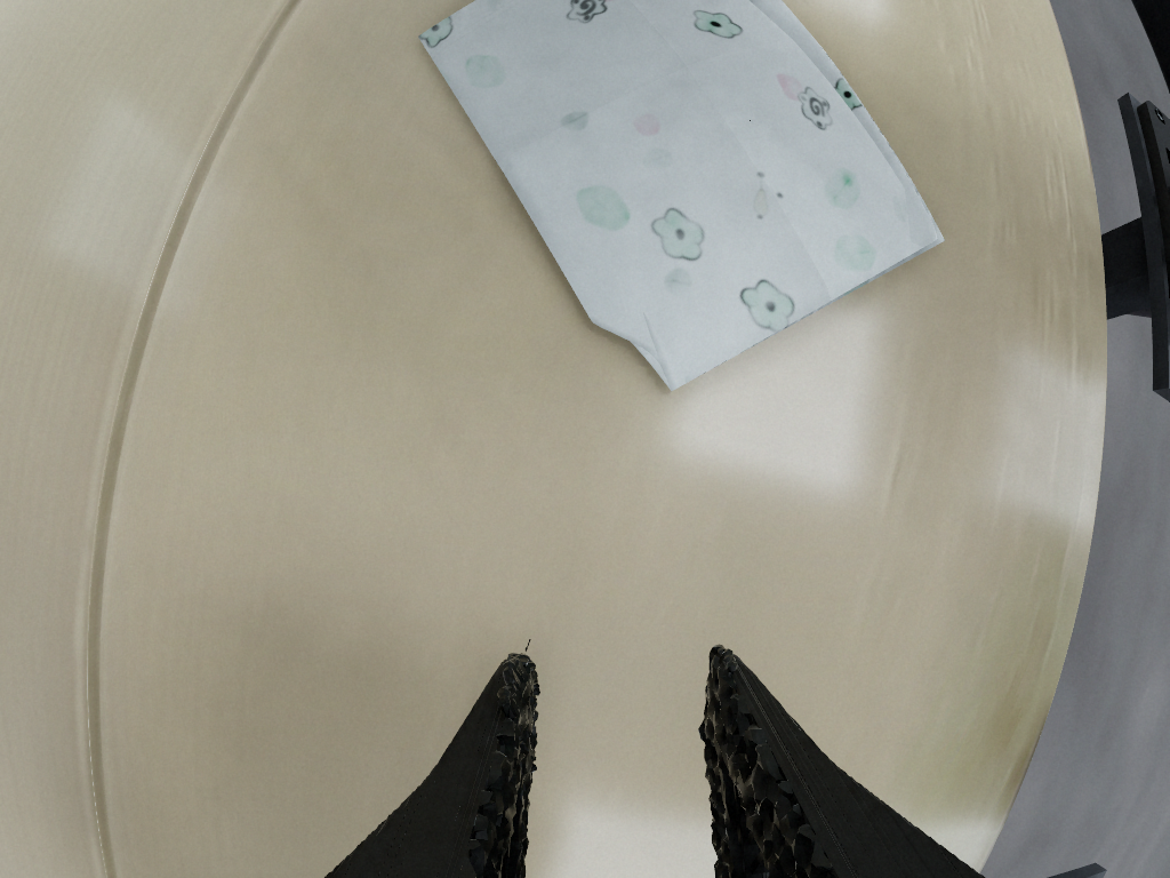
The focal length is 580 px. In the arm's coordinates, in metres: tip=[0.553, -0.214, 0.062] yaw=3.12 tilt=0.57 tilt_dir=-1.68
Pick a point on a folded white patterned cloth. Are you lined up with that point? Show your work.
Folded white patterned cloth: pixel (588, 114)
Spot straight below the gripper: (589, 588)
Offset right in the picture ~ -0.001 m
Offset up in the picture ~ 0.157 m
Picture right, in the arm's axes = (cos(yaw), sin(yaw)) = (cos(3.12), sin(3.12)) = (-1.000, 0.022)
Picture up, in the arm's axes = (-sin(yaw), cos(yaw)) = (-0.022, -1.000)
Move = offset right * picture right + offset up * picture up = -0.001 * (-1.000, 0.022) + 0.157 * (-0.022, -1.000) = (-0.002, -0.157) m
Target = tip + move = (0.553, -0.214) + (-0.002, -0.157) = (0.551, -0.371) m
Length of the move = sqrt((-0.002)**2 + (-0.157)**2) = 0.157 m
Lined up (within 0.02 m)? 0.157 >= 0.02, so no
